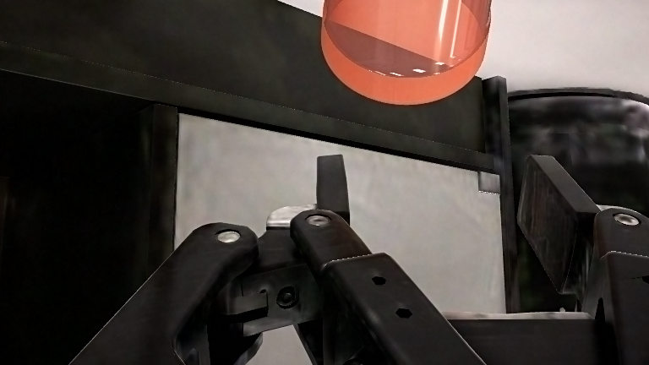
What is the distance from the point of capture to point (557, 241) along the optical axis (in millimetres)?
141

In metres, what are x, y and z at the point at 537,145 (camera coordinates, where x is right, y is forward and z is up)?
(0.184, 0.511, 0.032)

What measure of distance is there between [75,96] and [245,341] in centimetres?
19.6

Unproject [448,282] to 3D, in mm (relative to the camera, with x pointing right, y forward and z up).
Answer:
(85, 407, -69)

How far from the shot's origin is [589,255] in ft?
0.412

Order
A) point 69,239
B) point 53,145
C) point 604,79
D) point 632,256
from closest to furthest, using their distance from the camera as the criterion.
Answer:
1. point 632,256
2. point 69,239
3. point 53,145
4. point 604,79

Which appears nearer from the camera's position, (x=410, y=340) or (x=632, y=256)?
(x=410, y=340)

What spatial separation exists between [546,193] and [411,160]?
25.0cm

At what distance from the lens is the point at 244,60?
327mm

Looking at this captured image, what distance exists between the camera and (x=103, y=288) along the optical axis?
29.9 cm

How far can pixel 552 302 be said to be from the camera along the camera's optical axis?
483 mm

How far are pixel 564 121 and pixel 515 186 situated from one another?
71mm

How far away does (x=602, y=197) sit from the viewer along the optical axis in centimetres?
49.3

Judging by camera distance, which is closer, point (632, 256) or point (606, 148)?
point (632, 256)

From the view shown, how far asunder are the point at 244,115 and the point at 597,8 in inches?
8.90

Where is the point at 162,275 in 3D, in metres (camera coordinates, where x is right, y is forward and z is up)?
(-0.028, 0.103, -0.016)

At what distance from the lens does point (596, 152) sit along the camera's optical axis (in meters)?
0.505

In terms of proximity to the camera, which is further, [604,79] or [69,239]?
[604,79]

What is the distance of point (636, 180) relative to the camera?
0.508 metres

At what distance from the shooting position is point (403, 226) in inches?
15.09

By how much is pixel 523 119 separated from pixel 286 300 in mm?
442

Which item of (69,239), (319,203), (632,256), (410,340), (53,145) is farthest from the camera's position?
(53,145)

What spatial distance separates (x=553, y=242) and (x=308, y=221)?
63 millimetres
